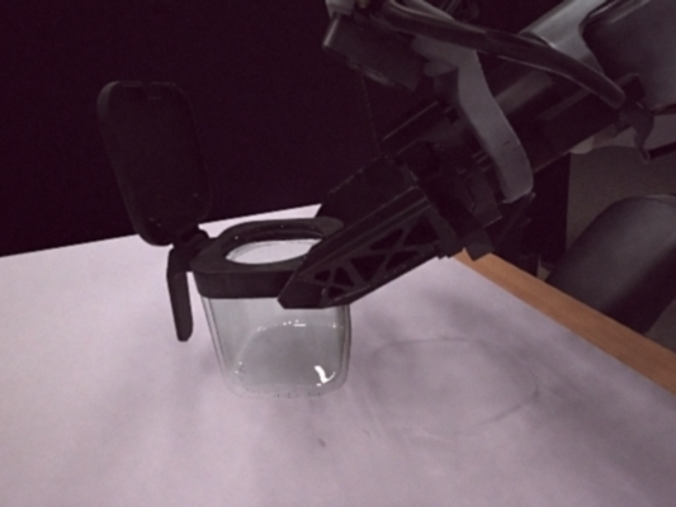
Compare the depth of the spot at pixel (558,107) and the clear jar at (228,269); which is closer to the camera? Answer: spot at pixel (558,107)
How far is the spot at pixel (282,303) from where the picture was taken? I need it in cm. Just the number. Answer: 15.8
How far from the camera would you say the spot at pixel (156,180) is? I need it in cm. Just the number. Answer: 17.7
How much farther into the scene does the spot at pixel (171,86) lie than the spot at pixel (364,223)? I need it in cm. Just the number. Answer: 5.1
